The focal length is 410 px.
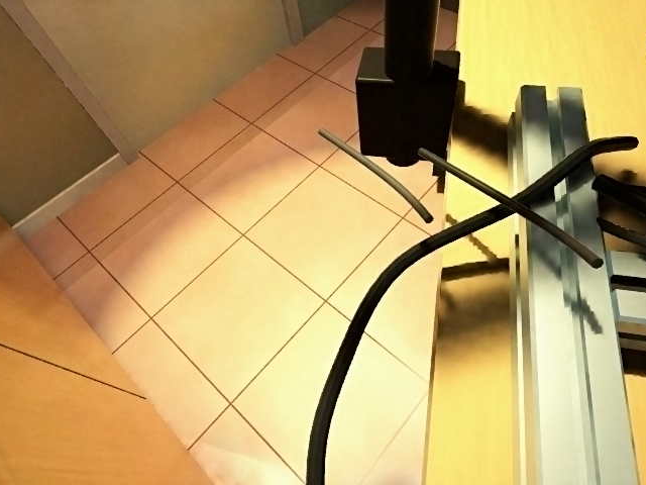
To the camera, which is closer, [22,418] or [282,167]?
[22,418]

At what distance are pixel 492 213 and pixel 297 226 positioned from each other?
1097 mm

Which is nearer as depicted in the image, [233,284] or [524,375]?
[524,375]

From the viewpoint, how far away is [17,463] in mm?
438

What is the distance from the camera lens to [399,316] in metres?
1.10

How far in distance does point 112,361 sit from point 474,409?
1008 millimetres

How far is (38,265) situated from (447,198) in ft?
4.24

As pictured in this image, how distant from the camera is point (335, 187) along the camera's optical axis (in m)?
1.37

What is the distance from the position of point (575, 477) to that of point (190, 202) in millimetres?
1398

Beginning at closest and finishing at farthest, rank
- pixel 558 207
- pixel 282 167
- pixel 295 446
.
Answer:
1. pixel 558 207
2. pixel 295 446
3. pixel 282 167

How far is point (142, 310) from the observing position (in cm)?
122.9

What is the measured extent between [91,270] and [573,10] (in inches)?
54.93

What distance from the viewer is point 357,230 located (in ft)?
4.16

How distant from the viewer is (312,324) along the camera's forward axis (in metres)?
1.13

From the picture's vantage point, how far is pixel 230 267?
1264 mm

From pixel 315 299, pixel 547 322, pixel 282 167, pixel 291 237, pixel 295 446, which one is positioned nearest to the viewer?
pixel 547 322

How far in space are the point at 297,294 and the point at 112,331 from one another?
0.54 meters

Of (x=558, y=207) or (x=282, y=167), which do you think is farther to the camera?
(x=282, y=167)

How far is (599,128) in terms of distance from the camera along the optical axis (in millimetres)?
298

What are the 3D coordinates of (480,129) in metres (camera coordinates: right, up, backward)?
(0.124, 0.088, -0.312)

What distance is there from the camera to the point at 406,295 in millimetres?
1134

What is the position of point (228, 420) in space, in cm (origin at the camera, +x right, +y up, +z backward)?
(-23.4, -44.4, -103.2)

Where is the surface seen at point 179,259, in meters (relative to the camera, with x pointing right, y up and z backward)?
(-0.449, -0.052, -1.306)
